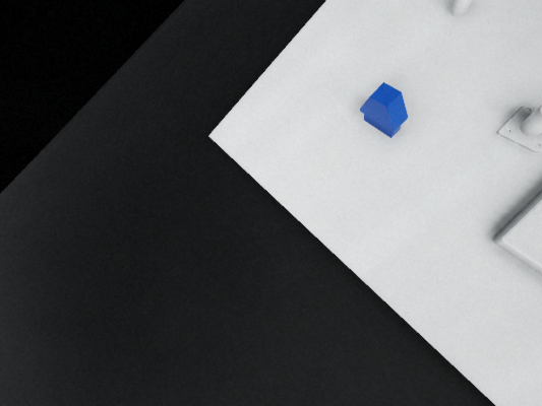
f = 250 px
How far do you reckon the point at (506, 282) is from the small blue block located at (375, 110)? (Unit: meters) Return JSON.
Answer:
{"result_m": 0.092}
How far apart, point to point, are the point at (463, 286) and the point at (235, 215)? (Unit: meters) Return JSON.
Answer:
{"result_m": 0.122}
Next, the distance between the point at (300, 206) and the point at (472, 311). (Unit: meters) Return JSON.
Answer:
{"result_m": 0.088}
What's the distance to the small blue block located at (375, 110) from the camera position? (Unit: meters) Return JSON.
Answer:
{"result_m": 0.125}
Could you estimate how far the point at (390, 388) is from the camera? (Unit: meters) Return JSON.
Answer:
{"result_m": 0.119}
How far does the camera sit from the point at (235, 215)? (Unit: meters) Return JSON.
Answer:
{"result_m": 0.166}
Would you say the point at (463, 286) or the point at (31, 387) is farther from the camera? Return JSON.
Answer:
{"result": "point at (31, 387)"}
